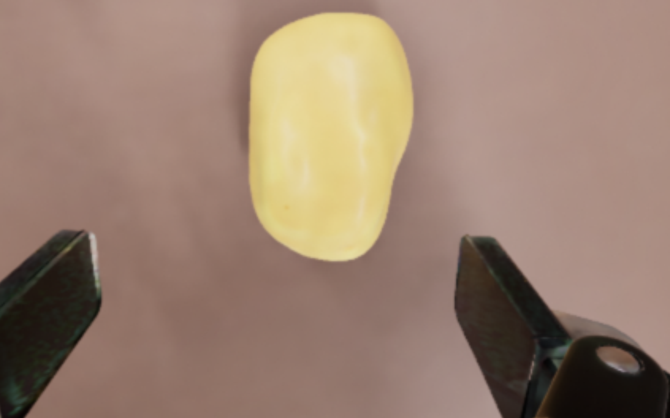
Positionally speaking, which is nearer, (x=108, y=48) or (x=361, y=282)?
(x=108, y=48)

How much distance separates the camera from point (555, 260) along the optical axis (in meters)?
0.23

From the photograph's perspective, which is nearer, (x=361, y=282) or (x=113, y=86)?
(x=113, y=86)

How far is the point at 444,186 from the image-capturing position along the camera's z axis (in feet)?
0.69

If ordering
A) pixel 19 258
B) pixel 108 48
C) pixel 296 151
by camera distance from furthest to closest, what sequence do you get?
pixel 19 258 → pixel 108 48 → pixel 296 151

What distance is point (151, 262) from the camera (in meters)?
0.22

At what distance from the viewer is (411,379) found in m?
0.26

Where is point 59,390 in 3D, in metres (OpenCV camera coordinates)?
(-0.152, 0.098, 0.254)

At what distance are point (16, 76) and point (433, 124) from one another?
176 mm

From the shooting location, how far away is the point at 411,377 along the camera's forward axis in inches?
10.19

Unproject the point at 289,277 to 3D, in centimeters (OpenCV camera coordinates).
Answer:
(-2.3, 3.2, 22.9)

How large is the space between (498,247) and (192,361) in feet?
0.65

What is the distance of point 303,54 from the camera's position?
143 mm

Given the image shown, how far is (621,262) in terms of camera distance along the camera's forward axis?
23.2cm

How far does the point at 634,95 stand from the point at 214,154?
0.584 feet

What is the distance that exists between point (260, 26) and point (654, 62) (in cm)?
15.9

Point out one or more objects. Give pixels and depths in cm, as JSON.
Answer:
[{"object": "yellow potato", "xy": [333, 114], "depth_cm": 14.5}]

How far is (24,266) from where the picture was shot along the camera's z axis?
0.283 ft
